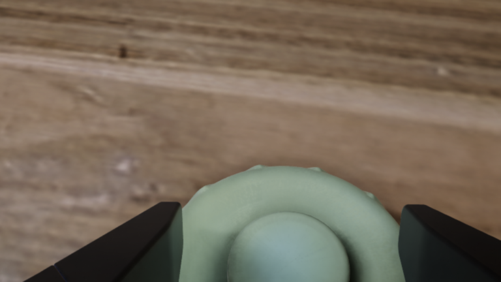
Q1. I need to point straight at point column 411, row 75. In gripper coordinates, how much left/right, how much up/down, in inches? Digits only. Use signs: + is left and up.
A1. -1.7, 0.5

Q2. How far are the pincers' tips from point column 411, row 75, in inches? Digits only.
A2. 3.6

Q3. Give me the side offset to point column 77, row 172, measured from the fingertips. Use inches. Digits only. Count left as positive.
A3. 2.3

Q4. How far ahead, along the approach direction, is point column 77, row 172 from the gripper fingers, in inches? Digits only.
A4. 1.9

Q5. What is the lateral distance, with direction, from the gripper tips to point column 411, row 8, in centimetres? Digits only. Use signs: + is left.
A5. -4.8

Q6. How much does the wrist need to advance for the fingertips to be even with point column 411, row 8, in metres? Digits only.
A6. 0.103

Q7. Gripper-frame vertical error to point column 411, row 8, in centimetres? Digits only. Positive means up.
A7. 3.1

